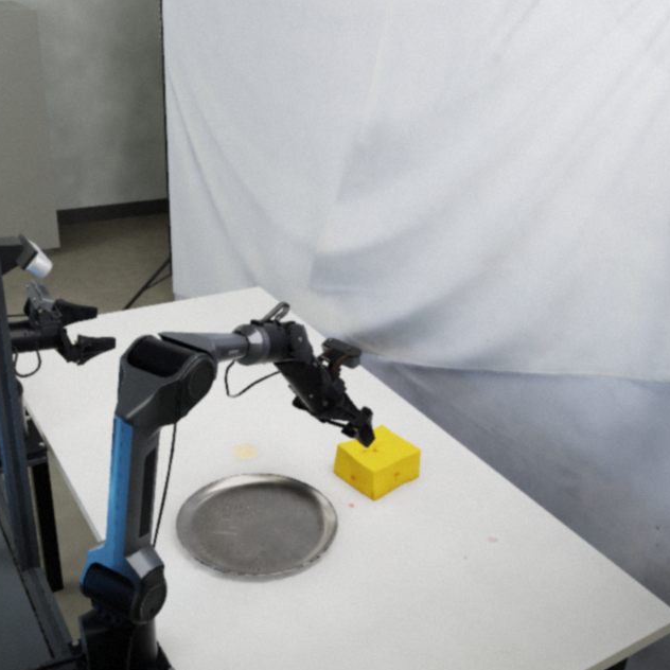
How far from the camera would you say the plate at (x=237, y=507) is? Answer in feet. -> 4.7
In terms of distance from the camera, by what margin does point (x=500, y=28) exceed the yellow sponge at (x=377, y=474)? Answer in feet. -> 0.9
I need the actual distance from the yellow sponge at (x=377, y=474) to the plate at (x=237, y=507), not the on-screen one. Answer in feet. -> 0.8
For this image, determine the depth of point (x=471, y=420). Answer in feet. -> 6.8
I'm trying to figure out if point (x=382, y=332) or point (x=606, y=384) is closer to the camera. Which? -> point (x=606, y=384)
